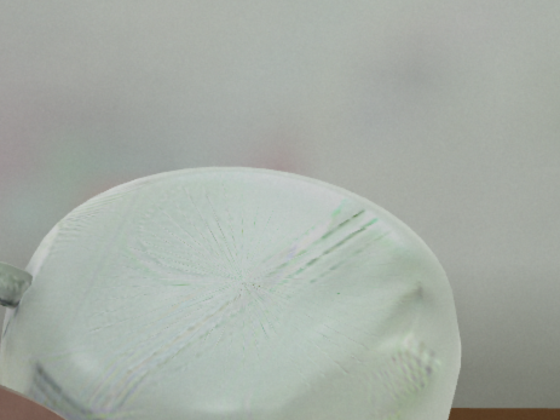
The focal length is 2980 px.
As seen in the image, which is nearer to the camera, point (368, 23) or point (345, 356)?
point (345, 356)

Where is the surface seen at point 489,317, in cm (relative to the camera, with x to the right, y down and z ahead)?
(8.9, 4.6, 126.0)

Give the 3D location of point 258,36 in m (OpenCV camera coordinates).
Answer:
(-0.009, -0.068, 1.162)

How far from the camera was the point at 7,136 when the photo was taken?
1.19m

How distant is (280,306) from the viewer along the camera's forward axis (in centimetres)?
77.4

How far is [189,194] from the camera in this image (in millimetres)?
809

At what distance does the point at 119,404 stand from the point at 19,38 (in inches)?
16.90

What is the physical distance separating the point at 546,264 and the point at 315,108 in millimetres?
130

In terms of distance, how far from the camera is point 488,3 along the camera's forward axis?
1160 millimetres

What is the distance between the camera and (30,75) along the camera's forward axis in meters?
1.17

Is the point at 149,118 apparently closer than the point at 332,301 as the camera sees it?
No

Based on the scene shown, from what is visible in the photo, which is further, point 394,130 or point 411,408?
point 394,130

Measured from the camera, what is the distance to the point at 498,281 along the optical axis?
124.8 centimetres

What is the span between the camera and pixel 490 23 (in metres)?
1.17

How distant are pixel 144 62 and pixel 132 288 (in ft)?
1.31

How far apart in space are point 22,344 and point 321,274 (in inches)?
3.19

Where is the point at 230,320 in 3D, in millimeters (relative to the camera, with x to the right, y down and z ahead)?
(-13, 28, 769)

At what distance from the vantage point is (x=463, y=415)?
1112 millimetres

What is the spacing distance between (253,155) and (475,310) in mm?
128

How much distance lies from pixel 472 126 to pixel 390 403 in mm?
453

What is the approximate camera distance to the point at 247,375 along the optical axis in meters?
0.75
